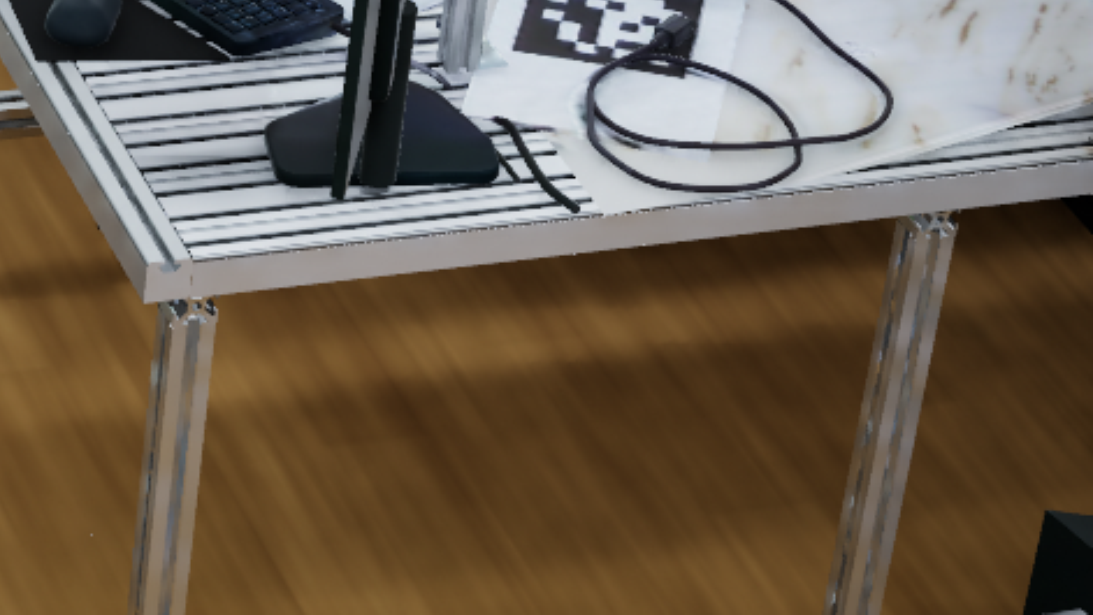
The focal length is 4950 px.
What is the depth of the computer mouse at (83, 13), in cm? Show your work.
Actual size ≈ 6.1 cm
Edges: (53, 0), (113, 27)
Size in the image = √((113 − 53)² + (27 − 0)²) = 66 px
Distance = focal length × actual size ÷ size in the image = 4950 × 6.1 ÷ 66 = 457.5 cm
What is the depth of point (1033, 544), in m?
5.198
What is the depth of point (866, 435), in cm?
454.3
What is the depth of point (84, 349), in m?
5.326
